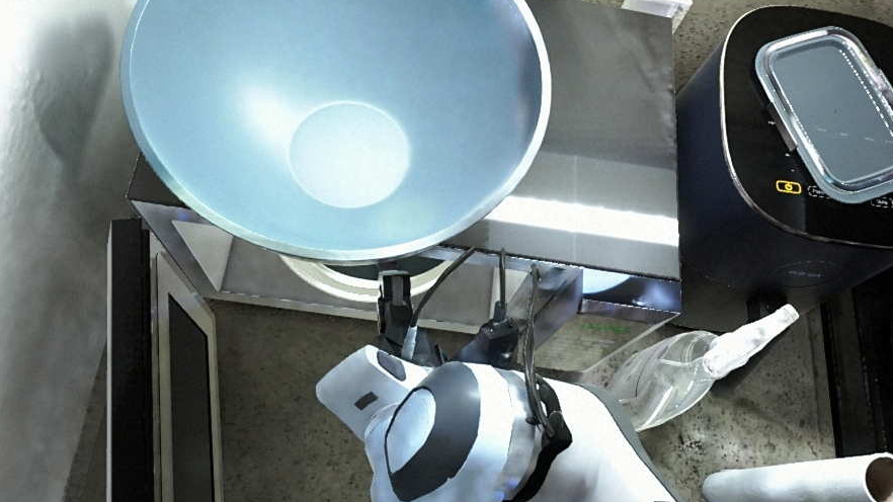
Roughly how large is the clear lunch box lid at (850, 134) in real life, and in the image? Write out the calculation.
True size ≈ 18.1 cm
Opposite edges: (794, 34), (883, 194)
Apparent size = √((883 - 794)² + (194 - 34)²) = 183 px
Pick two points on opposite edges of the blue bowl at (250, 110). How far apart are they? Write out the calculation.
True size ≈ 29.4 cm
Opposite edges: (137, 0), (532, 161)
Apparent size = √((532 - 137)² + (161 - 0)²) = 427 px
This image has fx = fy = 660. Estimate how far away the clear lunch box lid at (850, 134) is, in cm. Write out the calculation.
Depth = focal length × true size / apparent size = 660 × 18.1 / 183 = 65.3 cm
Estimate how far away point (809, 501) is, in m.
0.627
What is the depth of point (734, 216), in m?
0.639
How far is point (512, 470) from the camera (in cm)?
45.2
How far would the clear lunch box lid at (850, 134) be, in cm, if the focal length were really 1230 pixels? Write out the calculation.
Depth = focal length × true size / apparent size = 1230 × 18.1 / 183 = 121.7 cm
